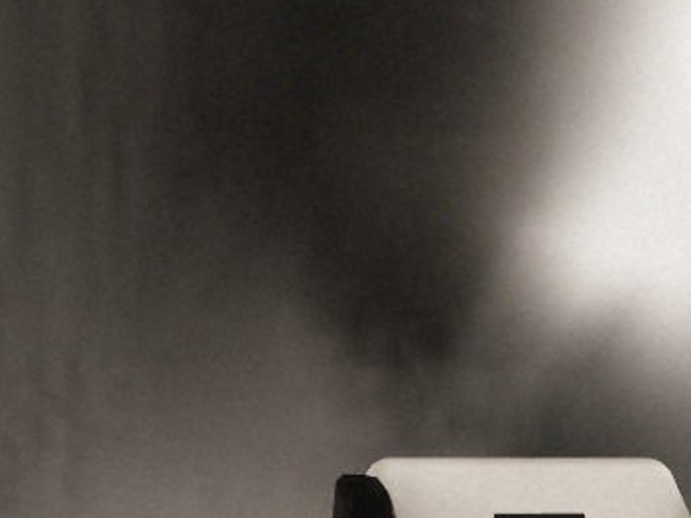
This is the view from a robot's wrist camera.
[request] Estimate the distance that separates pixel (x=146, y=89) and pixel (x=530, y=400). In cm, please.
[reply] Around 9.7 cm.
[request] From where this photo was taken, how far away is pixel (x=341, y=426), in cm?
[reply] About 16.8 cm.
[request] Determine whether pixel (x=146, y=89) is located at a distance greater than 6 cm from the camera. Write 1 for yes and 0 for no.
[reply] 1
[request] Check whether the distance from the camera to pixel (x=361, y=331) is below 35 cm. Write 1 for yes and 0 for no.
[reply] 1
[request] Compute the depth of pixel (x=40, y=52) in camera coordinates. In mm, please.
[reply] Around 111 mm.
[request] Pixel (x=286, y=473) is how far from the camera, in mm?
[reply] Approximately 177 mm.
